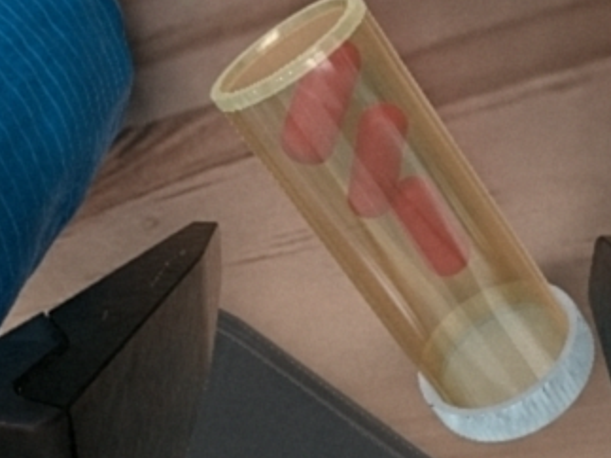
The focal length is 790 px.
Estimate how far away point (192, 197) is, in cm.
13.0
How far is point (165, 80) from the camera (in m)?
0.118
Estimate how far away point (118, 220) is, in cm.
13.6
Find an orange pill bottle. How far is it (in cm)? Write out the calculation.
Location: (445, 307)
Edge pixels: (272, 29), (536, 382)
Span in the image = √((536 − 272)² + (382 − 29)²) = 441 px
Actual span ≈ 6.0 cm
Depth = focal length × actual span / span in the image = 790 × 6.0 / 441 = 10.7 cm
